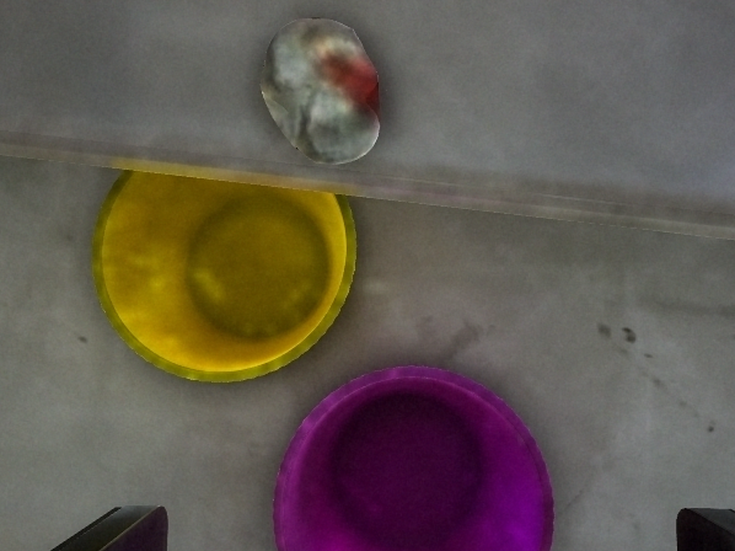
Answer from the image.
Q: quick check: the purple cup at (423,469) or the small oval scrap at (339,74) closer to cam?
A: The small oval scrap
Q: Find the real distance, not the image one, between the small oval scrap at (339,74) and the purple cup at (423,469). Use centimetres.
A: 10.6 centimeters
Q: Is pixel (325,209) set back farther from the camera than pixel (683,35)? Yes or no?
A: Yes
